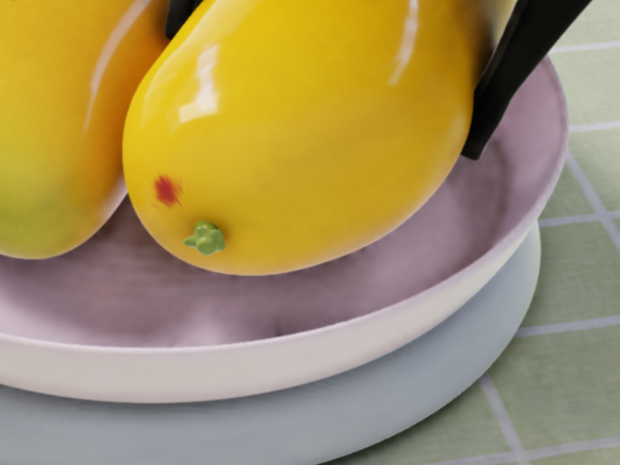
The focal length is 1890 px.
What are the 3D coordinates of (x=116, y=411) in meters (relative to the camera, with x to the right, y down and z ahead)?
(-0.039, 0.036, 0.382)

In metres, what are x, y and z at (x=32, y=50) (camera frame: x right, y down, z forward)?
(-0.056, -0.037, 0.384)

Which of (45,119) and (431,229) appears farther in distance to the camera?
(431,229)

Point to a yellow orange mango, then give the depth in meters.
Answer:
(252, 160), 0.354 meters

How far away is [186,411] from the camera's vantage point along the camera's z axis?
383 millimetres

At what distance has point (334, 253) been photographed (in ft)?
1.22

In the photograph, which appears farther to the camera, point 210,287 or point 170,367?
point 210,287

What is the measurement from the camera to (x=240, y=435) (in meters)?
0.39

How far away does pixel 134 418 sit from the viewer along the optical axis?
382 mm

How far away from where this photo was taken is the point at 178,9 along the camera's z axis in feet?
1.31

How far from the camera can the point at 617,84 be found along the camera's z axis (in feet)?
1.71

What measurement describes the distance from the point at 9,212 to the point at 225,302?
52 mm

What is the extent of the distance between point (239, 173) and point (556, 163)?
3.40 inches

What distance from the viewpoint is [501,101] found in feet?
1.27

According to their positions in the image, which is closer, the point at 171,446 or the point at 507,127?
the point at 171,446

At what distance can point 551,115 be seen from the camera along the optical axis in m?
0.43

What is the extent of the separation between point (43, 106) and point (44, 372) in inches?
2.13

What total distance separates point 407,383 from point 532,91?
86 mm
